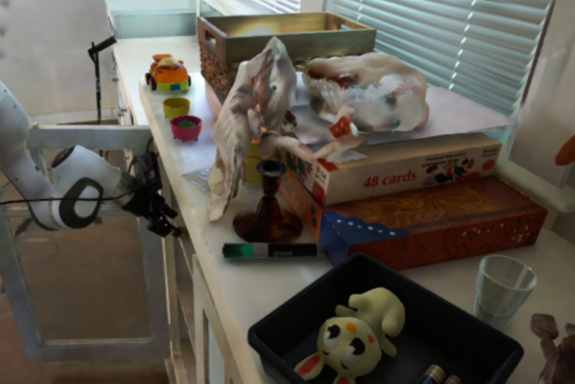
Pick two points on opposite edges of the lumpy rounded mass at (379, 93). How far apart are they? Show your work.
Actual span ≈ 15.2 cm
Opposite edges: (308, 93), (426, 93)
Apparent span = 426 − 308 = 118 px
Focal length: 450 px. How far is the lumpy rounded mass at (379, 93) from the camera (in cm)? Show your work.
Depth = focal length × actual span ÷ apparent span = 450 × 15.2 ÷ 118 = 58.0 cm
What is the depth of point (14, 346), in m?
1.702
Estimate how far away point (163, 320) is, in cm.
147.1
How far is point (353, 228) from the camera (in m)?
0.520
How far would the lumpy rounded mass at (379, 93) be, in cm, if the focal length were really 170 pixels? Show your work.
Depth = focal length × actual span ÷ apparent span = 170 × 15.2 ÷ 118 = 21.9 cm
